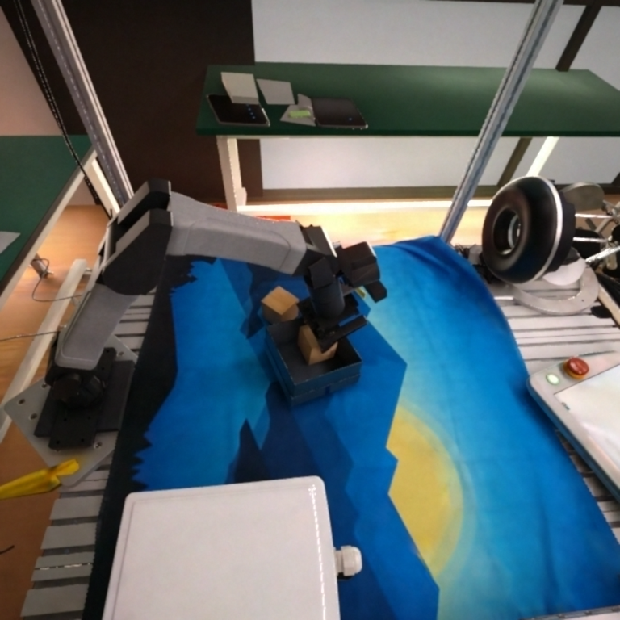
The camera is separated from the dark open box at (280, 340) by 79.2 centimeters.
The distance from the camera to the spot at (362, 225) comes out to 226.7 centimeters.
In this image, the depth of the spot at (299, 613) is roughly 37.7 centimeters.
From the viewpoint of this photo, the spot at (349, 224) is 226.7 centimeters away.
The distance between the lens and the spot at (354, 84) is 169.4 centimeters.
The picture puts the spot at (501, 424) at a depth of 72.6 centimeters.
